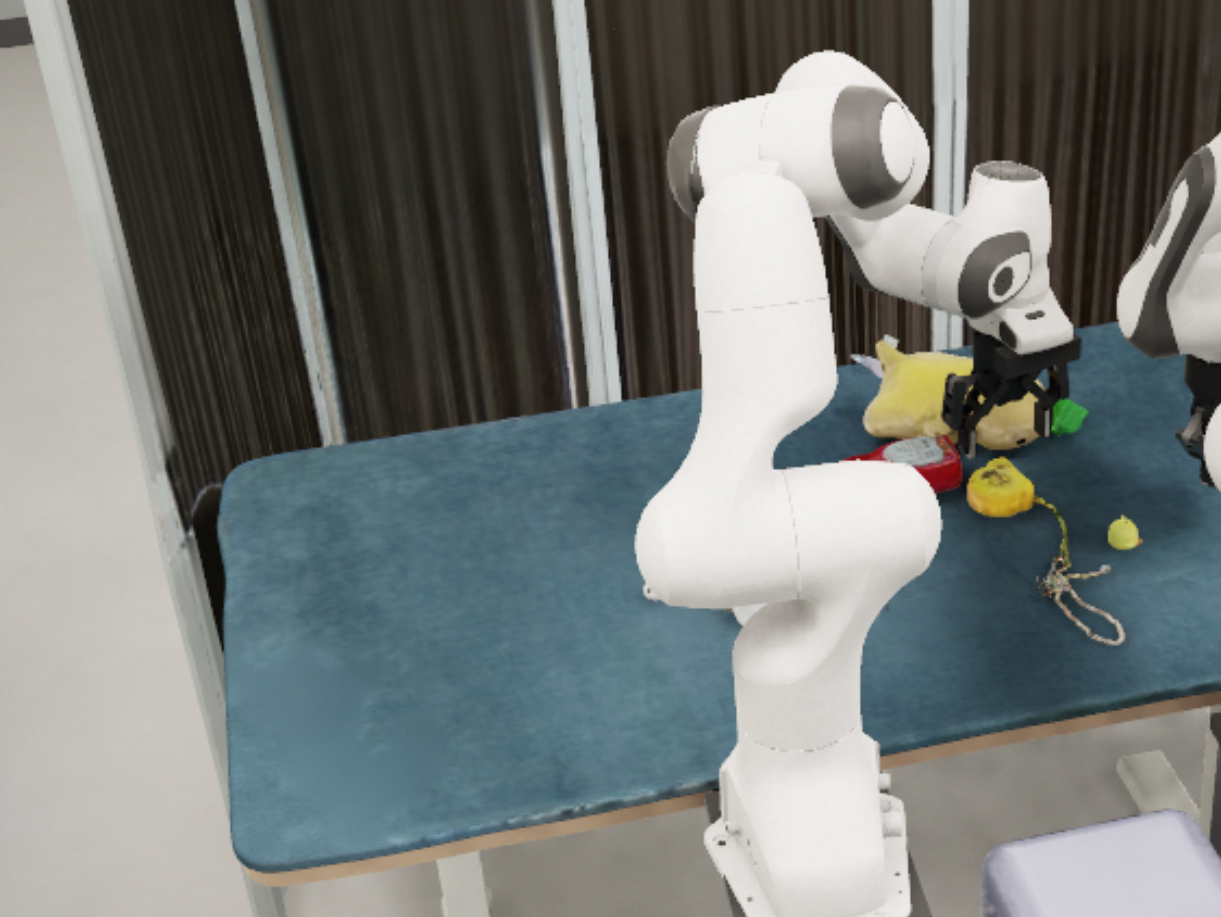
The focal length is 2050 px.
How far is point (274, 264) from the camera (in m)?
2.782
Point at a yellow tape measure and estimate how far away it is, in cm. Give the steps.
Pixel: (1000, 483)
Edge pixels: (967, 487), (1033, 487)
Size in pixels = 1033 - 967 = 66 px
Real size ≈ 7.4 cm
Distance from the camera = focal length · real size / size in pixels = 2050 · 7.4 / 66 = 229.8 cm
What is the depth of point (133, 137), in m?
2.332
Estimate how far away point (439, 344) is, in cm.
276.3
